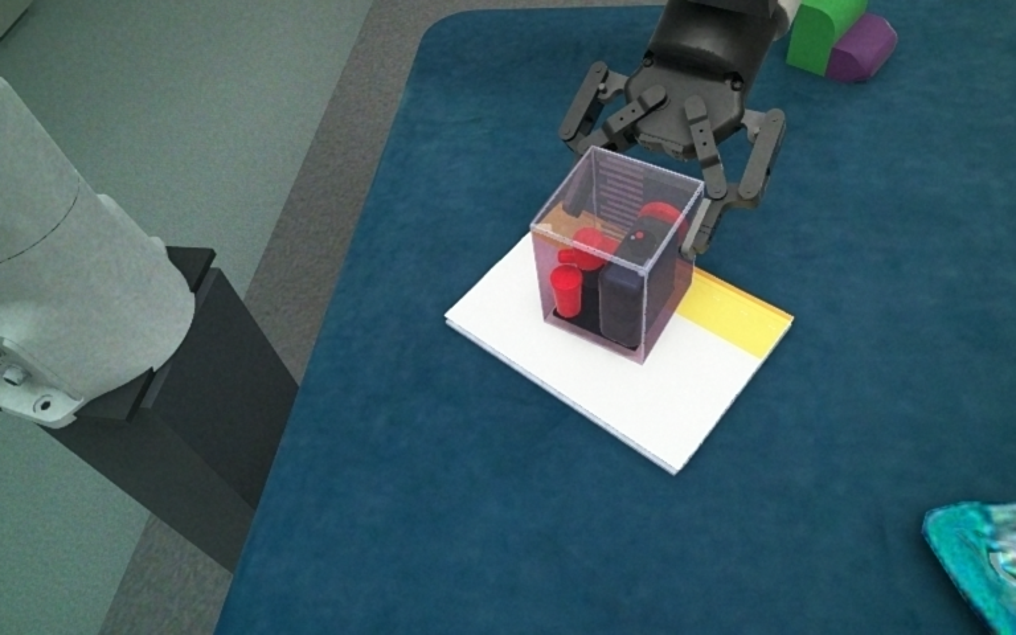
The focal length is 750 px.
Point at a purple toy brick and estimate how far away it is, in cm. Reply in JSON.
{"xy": [864, 52], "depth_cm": 67.3}
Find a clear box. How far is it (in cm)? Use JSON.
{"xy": [618, 290], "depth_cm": 46.7}
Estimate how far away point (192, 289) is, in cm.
63.5
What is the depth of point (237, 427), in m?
0.699
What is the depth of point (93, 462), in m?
0.701
